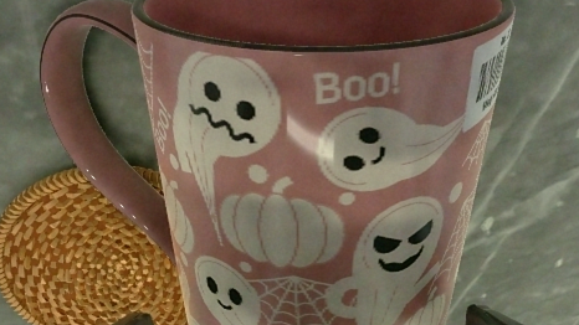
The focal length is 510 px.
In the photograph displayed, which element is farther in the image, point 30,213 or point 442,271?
point 30,213

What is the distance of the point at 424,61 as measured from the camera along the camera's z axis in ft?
0.295

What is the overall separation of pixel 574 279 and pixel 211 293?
0.201 meters

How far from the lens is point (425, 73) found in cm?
9.1

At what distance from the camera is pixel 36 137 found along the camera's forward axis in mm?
180

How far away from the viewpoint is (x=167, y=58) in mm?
100

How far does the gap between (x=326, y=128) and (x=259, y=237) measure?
1.19 inches

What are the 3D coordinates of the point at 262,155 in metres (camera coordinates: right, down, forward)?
(-0.005, -0.001, 0.098)

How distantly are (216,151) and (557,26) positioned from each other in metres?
0.141

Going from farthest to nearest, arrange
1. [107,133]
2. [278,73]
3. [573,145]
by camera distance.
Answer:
[573,145] > [107,133] > [278,73]

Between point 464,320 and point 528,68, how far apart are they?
13.2 centimetres

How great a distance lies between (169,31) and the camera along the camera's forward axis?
9.7 centimetres

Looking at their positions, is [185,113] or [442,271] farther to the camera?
[442,271]

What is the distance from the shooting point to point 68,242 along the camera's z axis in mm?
195

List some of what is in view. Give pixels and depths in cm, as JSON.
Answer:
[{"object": "pink cup", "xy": [323, 221], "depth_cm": 10.3}]

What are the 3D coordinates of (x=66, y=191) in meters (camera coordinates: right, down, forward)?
(-0.081, 0.011, 0.185)

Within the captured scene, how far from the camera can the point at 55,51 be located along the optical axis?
0.148 metres

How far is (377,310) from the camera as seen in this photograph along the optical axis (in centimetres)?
11.9
